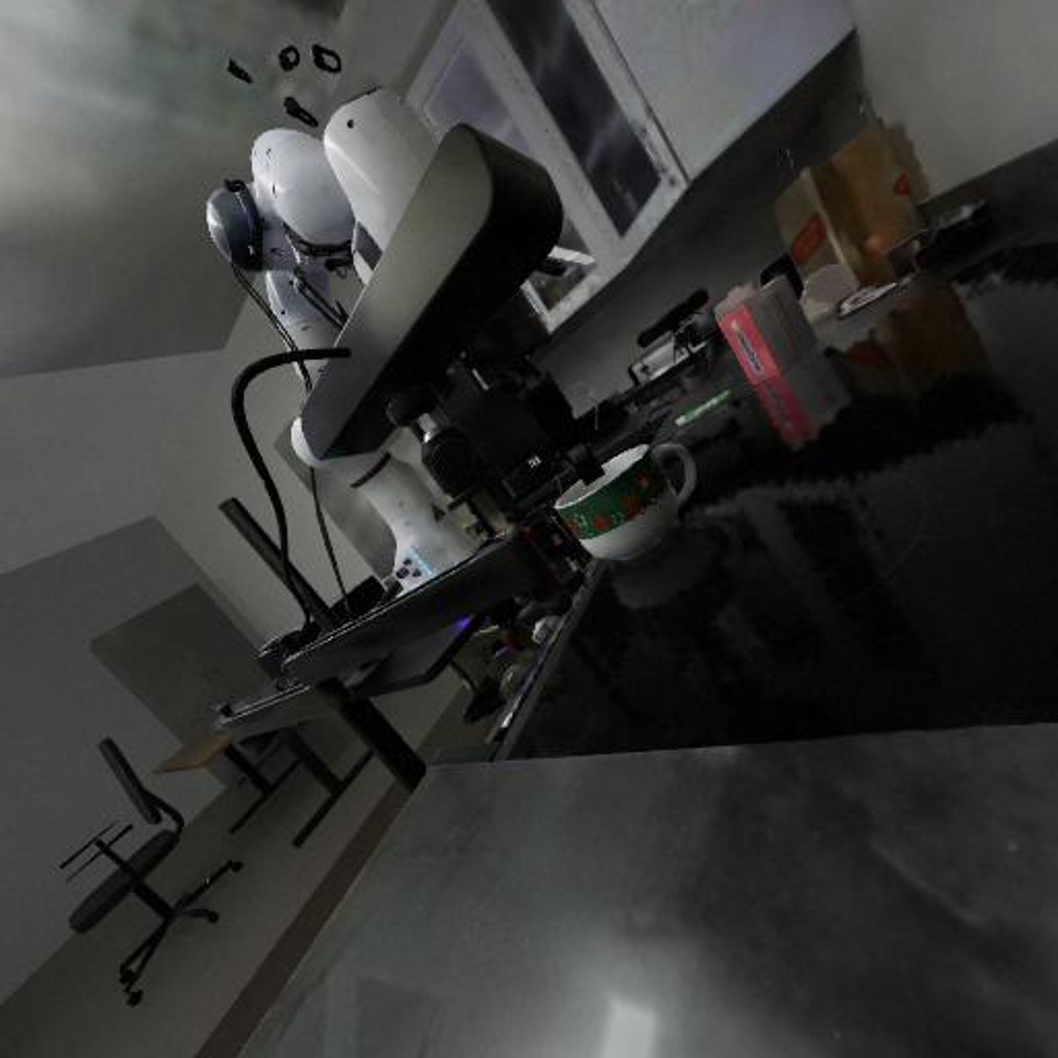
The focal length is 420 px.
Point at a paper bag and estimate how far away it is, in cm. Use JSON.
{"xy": [817, 220], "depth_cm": 100.9}
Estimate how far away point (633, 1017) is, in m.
0.132
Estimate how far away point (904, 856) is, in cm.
12.6
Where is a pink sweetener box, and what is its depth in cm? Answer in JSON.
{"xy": [767, 315], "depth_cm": 79.8}
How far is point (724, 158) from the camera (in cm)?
105.3
